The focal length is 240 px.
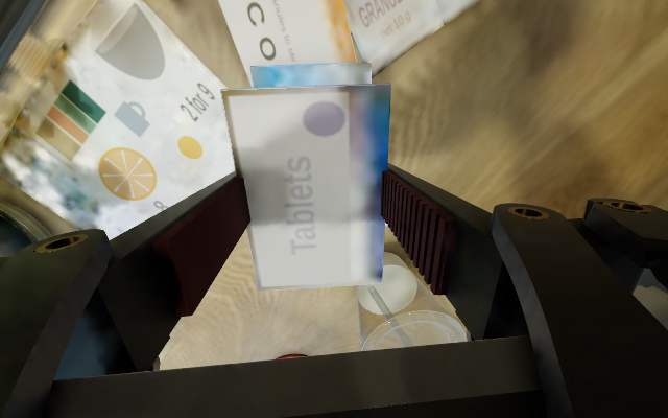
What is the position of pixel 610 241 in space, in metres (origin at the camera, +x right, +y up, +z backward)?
(0.047, -0.006, -0.040)

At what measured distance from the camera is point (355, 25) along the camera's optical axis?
19.8cm

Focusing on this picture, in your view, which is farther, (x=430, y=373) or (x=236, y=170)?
(x=236, y=170)

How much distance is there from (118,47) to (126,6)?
0.101 feet

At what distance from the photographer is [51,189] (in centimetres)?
22.8

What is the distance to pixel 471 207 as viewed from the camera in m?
0.06

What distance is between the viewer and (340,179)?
0.356 ft

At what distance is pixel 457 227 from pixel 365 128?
0.06 metres

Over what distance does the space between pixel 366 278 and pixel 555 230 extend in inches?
3.89

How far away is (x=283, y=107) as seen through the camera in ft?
0.32

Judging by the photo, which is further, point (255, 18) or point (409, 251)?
point (255, 18)

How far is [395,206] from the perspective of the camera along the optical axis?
0.305ft

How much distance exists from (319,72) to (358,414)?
0.513 feet

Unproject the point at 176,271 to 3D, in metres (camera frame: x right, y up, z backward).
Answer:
(-0.036, -0.014, -0.054)

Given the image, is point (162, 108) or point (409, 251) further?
point (162, 108)

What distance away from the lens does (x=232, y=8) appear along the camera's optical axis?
0.15m

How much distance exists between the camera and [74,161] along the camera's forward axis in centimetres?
22.1
